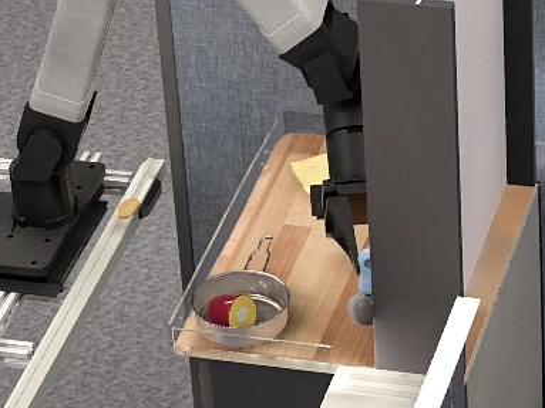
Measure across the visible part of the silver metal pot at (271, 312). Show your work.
Physical size ≈ 9.2 cm
Edges: (193, 310), (282, 282)
Size in the image = sqrt((282 - 193)^2 + (310 - 282)^2) = 93 px
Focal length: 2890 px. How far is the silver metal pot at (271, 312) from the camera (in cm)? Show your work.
Depth = focal length * physical size / size in the image = 2890 * 9.2 / 93 = 285.9 cm
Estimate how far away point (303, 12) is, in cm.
278.7
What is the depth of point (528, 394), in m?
3.140
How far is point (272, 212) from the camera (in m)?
3.022
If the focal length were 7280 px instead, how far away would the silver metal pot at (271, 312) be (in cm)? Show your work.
Depth = focal length * physical size / size in the image = 7280 * 9.2 / 93 = 720.2 cm
